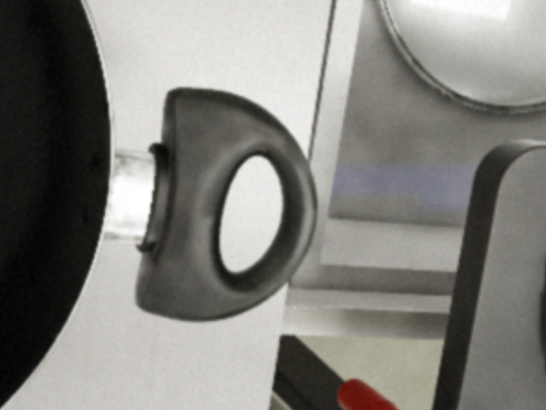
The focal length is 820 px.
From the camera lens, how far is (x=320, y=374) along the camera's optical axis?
0.811 m

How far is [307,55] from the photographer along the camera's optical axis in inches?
15.51

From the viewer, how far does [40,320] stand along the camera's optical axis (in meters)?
0.291

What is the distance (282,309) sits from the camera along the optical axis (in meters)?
0.422

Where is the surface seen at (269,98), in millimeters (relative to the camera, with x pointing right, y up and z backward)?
(-2, 50, -392)

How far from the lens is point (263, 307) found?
418 mm

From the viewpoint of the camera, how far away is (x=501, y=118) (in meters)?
0.677

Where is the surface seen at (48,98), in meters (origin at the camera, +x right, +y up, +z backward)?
(-0.095, 0.045, -0.337)

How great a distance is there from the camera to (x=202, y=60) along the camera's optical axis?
37.5cm

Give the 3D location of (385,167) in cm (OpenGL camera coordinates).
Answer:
(8.2, 2.9, -64.9)

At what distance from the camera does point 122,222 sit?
0.276 m

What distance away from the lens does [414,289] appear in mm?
537
